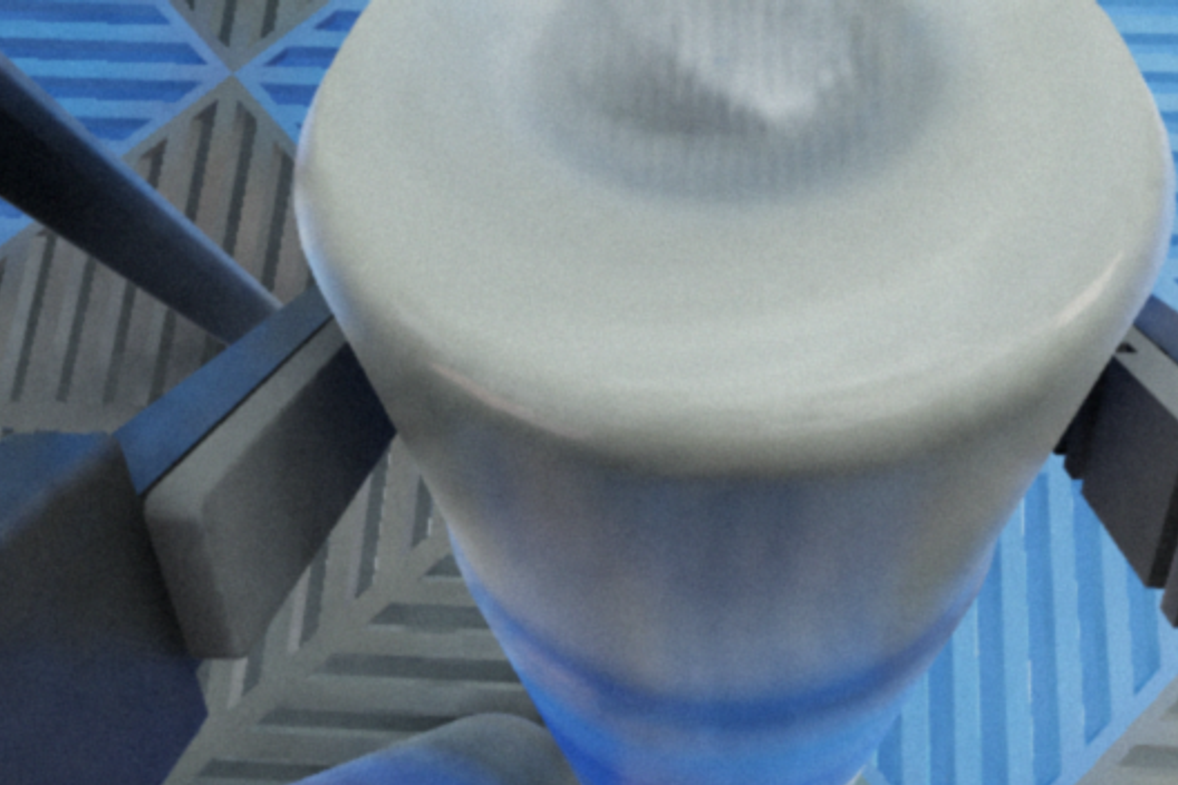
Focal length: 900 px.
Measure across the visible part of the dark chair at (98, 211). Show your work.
Physical span ≈ 2.4 cm
Opposite edges: (70, 243), (134, 171)
Apparent span = √((134 - 70)² + (243 - 171)²) = 96 px
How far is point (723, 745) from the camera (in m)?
0.085
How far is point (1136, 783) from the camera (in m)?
0.288
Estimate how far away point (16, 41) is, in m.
0.359
